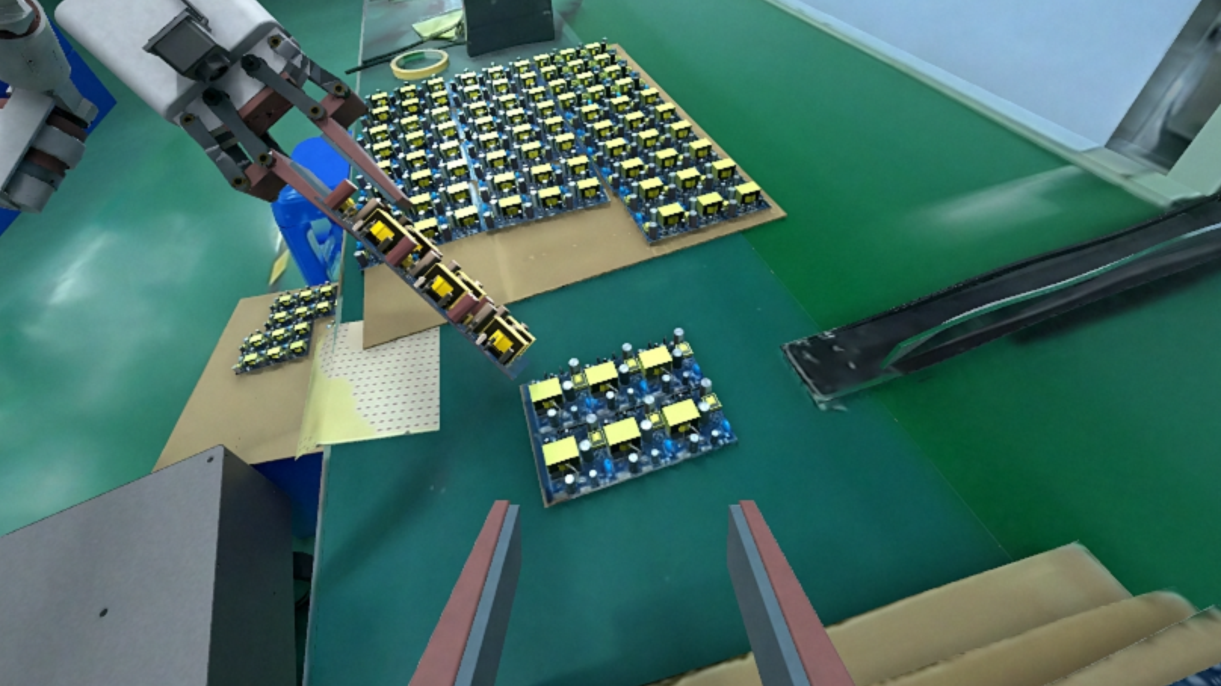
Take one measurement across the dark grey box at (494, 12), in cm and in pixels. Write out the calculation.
Physical size ≈ 15.0 cm
Edges: (464, 18), (551, 1)
Size in pixels = sqrt((551 - 464)^2 + (18 - 1)^2) = 89 px
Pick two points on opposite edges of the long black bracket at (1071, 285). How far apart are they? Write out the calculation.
Physical size ≈ 4.8 cm
Edges: (1059, 249), (1079, 306)
Size in pixels = sqrt((1079 - 1059)^2 + (306 - 249)^2) = 60 px
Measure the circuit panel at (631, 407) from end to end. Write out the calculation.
Physical size ≈ 13.4 cm
Edges: (531, 442), (711, 381)
Size in pixels = sqrt((711 - 531)^2 + (442 - 381)^2) = 190 px
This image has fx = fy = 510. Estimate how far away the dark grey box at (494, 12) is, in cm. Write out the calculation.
Distance from the camera = focal length * physical size / size in pixels = 510 * 15.0 / 89 = 86.0 cm
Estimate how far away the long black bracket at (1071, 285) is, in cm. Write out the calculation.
Distance from the camera = focal length * physical size / size in pixels = 510 * 4.8 / 60 = 40.8 cm
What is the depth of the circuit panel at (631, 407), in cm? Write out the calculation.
Distance from the camera = focal length * physical size / size in pixels = 510 * 13.4 / 190 = 36.0 cm
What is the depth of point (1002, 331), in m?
0.385
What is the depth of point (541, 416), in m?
0.370
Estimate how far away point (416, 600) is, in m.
0.298
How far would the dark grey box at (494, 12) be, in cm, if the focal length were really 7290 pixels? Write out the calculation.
Distance from the camera = focal length * physical size / size in pixels = 7290 * 15.0 / 89 = 1228.7 cm
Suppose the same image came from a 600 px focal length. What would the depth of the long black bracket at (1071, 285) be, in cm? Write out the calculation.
Distance from the camera = focal length * physical size / size in pixels = 600 * 4.8 / 60 = 48.0 cm
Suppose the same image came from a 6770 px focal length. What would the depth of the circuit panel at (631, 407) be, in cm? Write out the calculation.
Distance from the camera = focal length * physical size / size in pixels = 6770 * 13.4 / 190 = 477.5 cm
